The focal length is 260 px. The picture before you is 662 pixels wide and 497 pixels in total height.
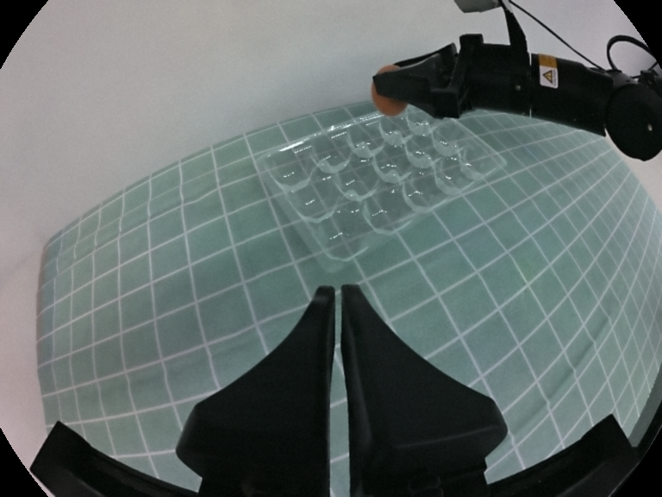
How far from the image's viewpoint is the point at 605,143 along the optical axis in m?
0.348

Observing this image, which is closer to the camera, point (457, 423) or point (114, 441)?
point (457, 423)

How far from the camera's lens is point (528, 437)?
0.427 ft

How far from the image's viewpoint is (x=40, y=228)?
22.3cm

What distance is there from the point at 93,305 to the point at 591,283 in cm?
56.9

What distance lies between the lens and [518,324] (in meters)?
0.181

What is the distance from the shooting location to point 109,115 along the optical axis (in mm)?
192

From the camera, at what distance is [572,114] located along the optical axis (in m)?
0.111

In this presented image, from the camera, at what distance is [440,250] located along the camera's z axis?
219mm

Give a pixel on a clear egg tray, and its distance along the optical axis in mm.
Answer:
[402, 154], 257 mm

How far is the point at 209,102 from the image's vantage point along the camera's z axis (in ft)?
0.826

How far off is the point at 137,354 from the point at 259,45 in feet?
1.107

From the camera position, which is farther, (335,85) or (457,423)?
(335,85)

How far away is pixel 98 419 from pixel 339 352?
0.252m

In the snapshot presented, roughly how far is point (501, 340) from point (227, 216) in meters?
0.278

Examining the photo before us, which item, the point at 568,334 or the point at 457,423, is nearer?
the point at 457,423

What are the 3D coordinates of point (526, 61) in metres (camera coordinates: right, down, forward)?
(0.138, -0.132, 0.112)

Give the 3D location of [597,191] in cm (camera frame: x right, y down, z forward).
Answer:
(45.1, -9.7, 26.3)
